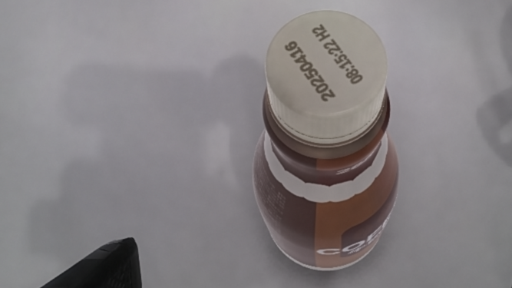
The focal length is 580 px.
- the brown coffee bottle near (302,196) offset from gripper (L/R): Left: 0.7 cm.
- closer object to fingertips pixel (323,166) vs pixel (341,260): Pixel (323,166).
- remaining stroke from the fingertips to the brown coffee bottle near (302,196): 7.1 cm.
- pixel (24,259) horizontal side vs hand: Left.
- range to pixel (24,259): 29.3 cm.
